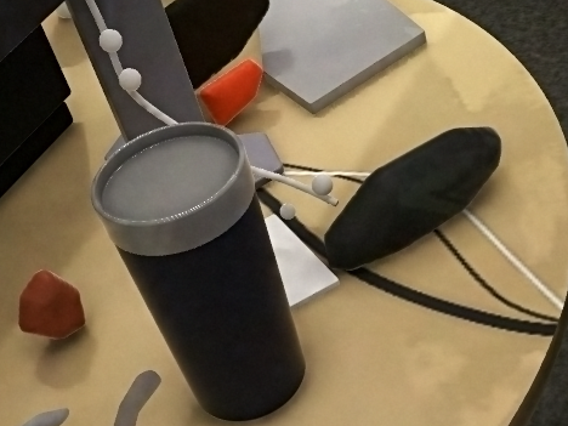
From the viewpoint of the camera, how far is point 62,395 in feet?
2.53

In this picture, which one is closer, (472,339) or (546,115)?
(472,339)

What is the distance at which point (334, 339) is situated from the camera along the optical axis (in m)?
0.75

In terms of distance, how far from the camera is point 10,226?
3.073 ft

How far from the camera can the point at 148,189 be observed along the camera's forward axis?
2.065 ft

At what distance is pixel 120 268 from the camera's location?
858 mm

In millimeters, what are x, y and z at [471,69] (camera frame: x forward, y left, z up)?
(943, -159, 121)

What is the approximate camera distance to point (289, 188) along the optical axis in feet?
2.89

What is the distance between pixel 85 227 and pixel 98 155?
0.10 metres

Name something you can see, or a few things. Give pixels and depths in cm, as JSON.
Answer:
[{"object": "grey square slab", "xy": [304, 20], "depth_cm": 105.0}, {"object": "tumbler", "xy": [185, 170], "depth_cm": 63.5}, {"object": "orange-red block", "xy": [233, 91], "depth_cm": 94.4}, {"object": "black pouch", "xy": [415, 185], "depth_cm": 76.8}]

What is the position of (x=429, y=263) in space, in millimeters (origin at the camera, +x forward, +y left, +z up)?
(778, -101, -36)

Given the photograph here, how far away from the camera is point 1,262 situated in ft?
2.96

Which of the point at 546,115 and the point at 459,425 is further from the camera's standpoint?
the point at 546,115

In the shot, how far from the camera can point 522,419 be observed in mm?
677

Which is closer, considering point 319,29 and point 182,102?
point 182,102

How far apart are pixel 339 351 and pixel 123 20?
0.30 m

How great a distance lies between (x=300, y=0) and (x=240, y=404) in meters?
0.51

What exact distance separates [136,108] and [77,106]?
0.20m
